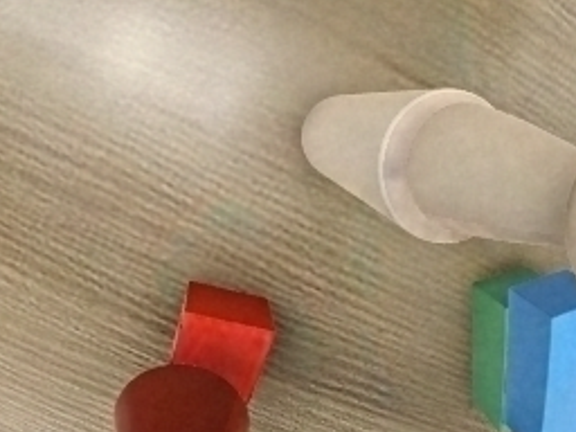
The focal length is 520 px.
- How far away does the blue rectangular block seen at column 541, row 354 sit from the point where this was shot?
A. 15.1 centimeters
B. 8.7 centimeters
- A.
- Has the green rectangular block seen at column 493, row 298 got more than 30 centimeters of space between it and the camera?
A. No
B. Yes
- A.
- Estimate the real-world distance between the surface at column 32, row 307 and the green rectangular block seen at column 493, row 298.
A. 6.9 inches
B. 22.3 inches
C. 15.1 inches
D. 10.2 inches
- A.
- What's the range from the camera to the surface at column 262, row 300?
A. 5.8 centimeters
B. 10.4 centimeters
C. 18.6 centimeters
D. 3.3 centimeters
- C.
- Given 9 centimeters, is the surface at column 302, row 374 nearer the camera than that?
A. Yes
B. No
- B.
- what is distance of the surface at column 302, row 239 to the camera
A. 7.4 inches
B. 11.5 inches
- A.
